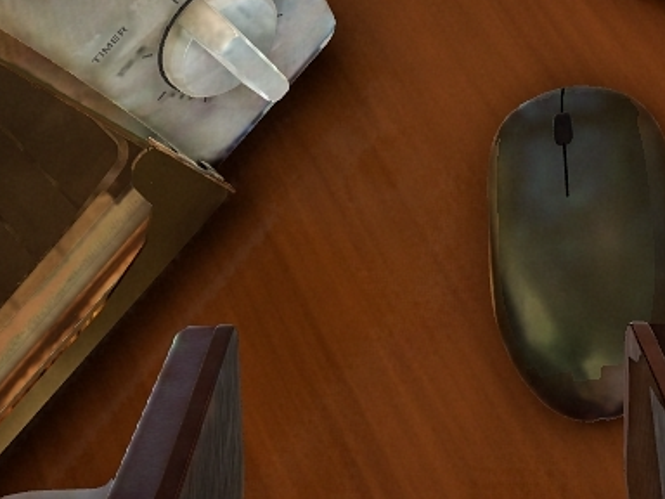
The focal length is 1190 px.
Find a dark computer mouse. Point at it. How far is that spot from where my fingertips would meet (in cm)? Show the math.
Where the fingertips would meet: pixel (435, 401), depth: about 13.3 cm
Dark computer mouse: pixel (591, 208), depth: about 31.5 cm
Forward = object depth - fingertip depth = 31.5 - 13.3 = 18.2 cm
Right of the fingertips: about 4.1 cm
Down from the fingertips: about -1.3 cm
Total distance = sqrt(forward^2 + right^2 + down^2) = sqrt(18.2^2 + 4.1^2 + (-1.3)^2) = 18.7 cm
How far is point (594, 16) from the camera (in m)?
0.362
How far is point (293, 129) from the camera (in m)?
0.384
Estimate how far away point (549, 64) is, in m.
0.362
